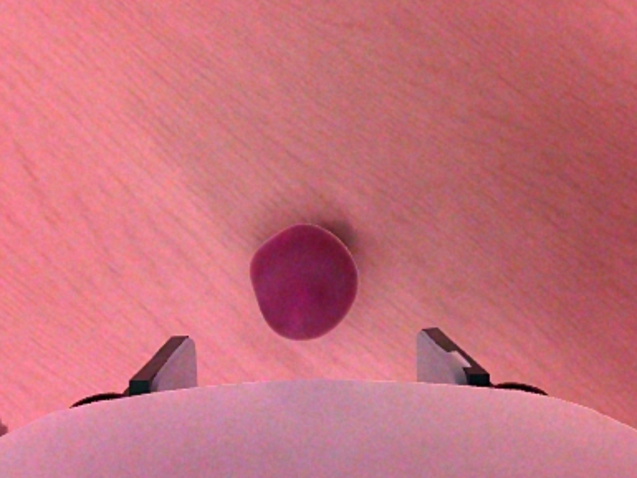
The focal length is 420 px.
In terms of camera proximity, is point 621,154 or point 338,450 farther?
point 621,154

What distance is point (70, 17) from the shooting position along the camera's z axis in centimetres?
21.4

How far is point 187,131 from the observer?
0.220 metres

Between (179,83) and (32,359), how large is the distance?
0.569ft

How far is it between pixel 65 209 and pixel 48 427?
0.624ft

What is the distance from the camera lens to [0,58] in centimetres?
21.4

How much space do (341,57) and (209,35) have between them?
71 millimetres

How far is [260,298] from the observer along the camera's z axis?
0.185m

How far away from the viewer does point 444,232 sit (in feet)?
0.754

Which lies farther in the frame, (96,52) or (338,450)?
(96,52)

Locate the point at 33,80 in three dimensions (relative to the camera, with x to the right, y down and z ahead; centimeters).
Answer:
(-15.1, -8.4, 21.5)

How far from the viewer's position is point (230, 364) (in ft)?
0.760

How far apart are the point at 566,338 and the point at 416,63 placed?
172 millimetres

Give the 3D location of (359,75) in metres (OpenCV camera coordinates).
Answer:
(0.022, -0.087, 0.221)

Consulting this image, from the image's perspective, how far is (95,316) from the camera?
0.227 meters

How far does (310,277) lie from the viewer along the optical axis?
17.8 centimetres
